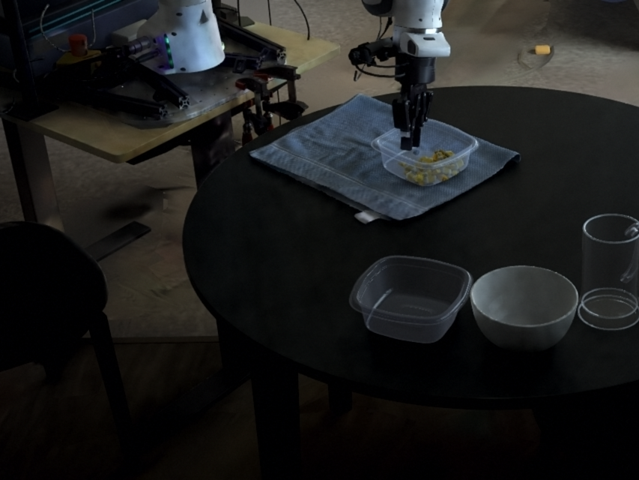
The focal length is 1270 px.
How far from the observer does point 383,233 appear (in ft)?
7.286

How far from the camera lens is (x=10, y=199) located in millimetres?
3993

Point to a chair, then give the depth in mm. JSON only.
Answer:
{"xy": [61, 289], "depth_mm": 2648}

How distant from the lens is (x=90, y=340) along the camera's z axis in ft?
10.832

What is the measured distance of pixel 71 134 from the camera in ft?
8.497

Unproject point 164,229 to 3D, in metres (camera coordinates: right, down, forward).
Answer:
(-0.460, -0.032, 3.768)

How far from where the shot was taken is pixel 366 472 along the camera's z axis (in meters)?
2.794

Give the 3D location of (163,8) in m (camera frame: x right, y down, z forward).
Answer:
(-0.326, -0.484, 2.660)

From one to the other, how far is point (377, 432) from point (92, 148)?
932mm

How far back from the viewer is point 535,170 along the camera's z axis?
7.811ft

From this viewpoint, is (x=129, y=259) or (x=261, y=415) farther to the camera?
(x=129, y=259)

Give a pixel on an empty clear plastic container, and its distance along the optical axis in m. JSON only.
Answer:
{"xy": [419, 308], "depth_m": 2.015}

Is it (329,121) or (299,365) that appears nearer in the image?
(299,365)

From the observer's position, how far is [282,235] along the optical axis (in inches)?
88.12

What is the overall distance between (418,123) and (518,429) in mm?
871

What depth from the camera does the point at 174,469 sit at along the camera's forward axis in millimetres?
2849

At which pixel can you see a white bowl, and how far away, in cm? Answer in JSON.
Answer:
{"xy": [500, 299], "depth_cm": 196.6}

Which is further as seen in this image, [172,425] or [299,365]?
[172,425]

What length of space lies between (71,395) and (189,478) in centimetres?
45.5

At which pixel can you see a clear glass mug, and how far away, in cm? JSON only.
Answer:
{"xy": [601, 269], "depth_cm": 188.9}

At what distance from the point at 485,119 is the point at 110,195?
1713 millimetres
